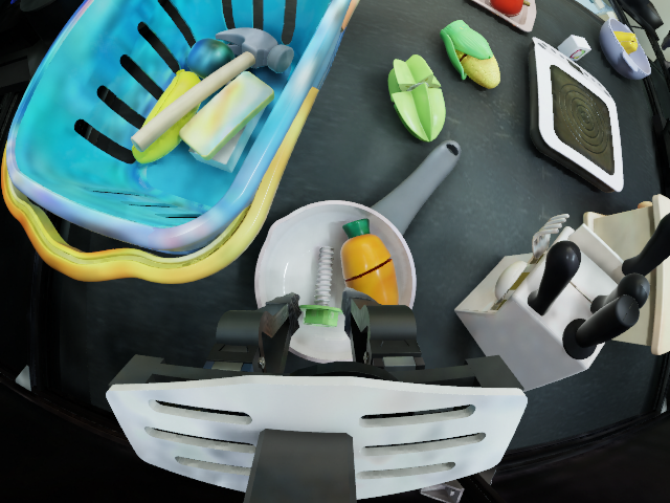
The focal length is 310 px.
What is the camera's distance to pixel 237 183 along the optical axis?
0.386 ft

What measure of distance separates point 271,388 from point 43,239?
148mm

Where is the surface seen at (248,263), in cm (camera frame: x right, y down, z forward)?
(-6.9, 1.0, 24.4)

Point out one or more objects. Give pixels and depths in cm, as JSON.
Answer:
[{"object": "green toy star fruit", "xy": [417, 119], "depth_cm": 24.3}, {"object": "white block", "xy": [575, 52], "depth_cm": 28.5}, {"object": "white stove", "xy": [561, 92], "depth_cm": 25.6}, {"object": "hammer", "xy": [258, 43], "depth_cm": 22.6}, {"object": "blue basket", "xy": [35, 138], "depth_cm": 12.4}, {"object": "green toy screw", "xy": [319, 314], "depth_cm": 21.4}]

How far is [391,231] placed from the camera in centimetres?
22.9

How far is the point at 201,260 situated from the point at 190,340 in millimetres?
149

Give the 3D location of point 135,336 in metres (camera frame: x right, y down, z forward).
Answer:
(-0.175, 0.075, 0.229)

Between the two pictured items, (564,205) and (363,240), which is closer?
(363,240)

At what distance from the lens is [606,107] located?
266 mm

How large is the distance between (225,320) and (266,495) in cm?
7.6

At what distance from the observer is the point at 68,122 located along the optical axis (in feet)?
0.486

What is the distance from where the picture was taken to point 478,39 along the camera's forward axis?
23.7 cm

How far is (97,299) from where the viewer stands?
0.745ft

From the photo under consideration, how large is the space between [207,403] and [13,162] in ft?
0.579

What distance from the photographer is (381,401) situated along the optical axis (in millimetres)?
82

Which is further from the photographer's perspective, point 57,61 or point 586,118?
point 586,118

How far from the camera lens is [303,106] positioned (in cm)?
13.0

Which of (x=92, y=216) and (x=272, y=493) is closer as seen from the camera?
(x=272, y=493)
